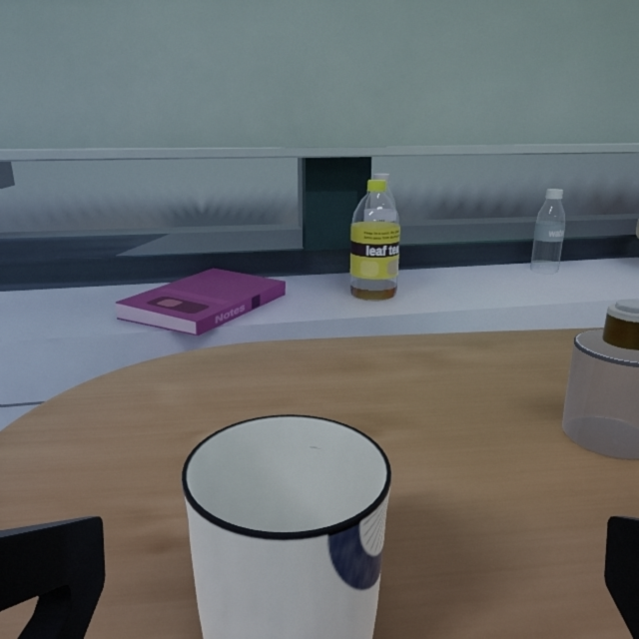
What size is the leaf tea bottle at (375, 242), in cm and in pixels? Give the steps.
Physical size ≈ 20.3 cm
Opposite edges: (375, 179), (375, 300)
Size in the image = 300 - 179 = 121 px
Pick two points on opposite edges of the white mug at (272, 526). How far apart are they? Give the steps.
Physical size ≈ 6.9 cm
Opposite edges: (188, 526), (385, 526)
Size in the image = 385 - 188 = 197 px
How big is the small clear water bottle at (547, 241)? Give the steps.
Physical size ≈ 17.2 cm
Opposite edges: (544, 274), (554, 188)
Size in the image = √((554 - 544)² + (274 - 188)²) = 87 px
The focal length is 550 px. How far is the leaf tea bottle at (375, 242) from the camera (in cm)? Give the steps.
Depth = focal length · physical size / size in the image = 550 · 20.3 / 121 = 92.3 cm
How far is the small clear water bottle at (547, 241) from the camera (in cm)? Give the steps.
Depth = focal length · physical size / size in the image = 550 · 17.2 / 87 = 108.7 cm
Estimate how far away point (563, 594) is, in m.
0.273
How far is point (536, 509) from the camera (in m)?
0.335
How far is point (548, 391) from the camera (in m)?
0.489
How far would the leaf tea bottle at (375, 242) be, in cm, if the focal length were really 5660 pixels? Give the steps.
Depth = focal length · physical size / size in the image = 5660 · 20.3 / 121 = 949.6 cm
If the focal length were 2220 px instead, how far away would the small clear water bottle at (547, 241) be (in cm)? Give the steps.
Depth = focal length · physical size / size in the image = 2220 · 17.2 / 87 = 438.9 cm
